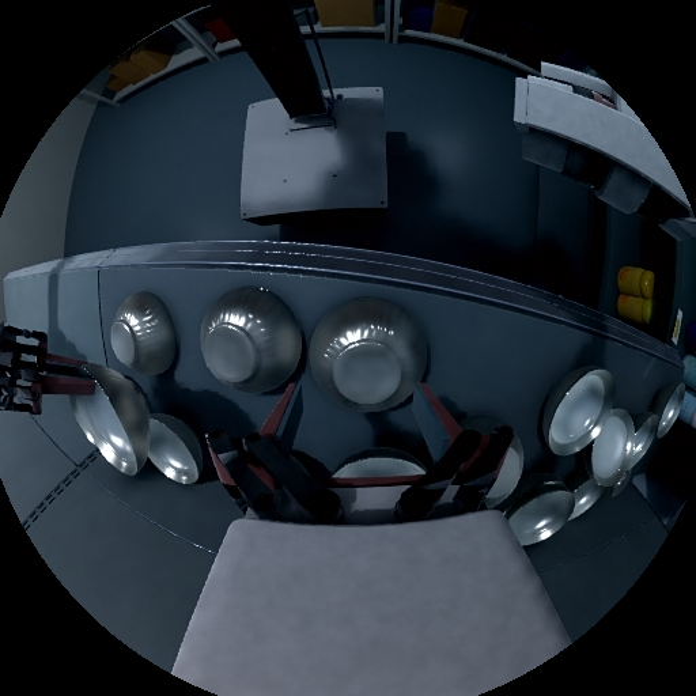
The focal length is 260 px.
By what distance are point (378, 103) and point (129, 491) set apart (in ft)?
4.234

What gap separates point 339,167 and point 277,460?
0.953m

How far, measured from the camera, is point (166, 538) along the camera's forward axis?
0.202 m

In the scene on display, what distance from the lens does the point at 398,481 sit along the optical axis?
0.081 metres

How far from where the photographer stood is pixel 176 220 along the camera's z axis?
1.224m

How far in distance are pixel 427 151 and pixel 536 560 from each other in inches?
61.24

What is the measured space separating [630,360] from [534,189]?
52.96 inches

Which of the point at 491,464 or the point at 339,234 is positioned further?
the point at 339,234

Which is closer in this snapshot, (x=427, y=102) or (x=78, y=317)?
(x=78, y=317)

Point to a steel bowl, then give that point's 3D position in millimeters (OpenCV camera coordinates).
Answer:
(118, 411), at (-181, 50, 140)

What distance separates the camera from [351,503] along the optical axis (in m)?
0.072

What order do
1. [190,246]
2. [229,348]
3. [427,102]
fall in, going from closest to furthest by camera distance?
[229,348] < [190,246] < [427,102]

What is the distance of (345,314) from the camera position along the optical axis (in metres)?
0.218

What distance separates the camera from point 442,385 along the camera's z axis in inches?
10.16

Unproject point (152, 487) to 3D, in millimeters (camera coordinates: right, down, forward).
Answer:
(-295, 211, 267)

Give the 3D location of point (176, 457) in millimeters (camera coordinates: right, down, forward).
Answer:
(-265, 169, 307)

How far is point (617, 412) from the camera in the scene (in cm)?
21.7

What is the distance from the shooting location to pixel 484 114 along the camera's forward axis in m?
0.872
